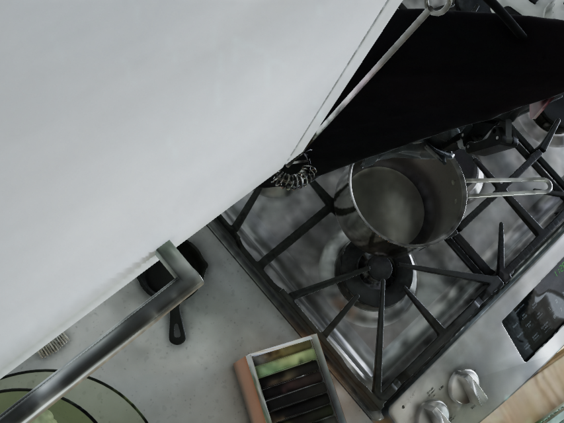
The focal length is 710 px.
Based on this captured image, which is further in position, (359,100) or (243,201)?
(243,201)

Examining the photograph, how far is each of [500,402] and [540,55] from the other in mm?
715

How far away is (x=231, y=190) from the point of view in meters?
0.463

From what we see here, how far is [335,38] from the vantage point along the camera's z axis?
32.2cm

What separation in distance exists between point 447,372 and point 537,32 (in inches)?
25.20

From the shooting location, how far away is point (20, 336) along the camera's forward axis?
0.385 m

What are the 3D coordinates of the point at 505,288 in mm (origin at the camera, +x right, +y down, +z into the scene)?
(343, 118, 1075)

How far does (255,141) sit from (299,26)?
4.89 inches

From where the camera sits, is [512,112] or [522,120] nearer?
[512,112]

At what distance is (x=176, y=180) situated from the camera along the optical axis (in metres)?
0.337

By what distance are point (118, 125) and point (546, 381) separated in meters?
1.198

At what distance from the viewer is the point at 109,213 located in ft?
0.995

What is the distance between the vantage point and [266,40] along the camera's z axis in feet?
0.840

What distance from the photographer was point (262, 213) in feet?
3.559

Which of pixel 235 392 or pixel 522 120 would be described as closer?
pixel 235 392

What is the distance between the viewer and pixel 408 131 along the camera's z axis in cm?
58.6

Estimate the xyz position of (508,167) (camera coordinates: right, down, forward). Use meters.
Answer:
(0.390, -0.076, 1.208)
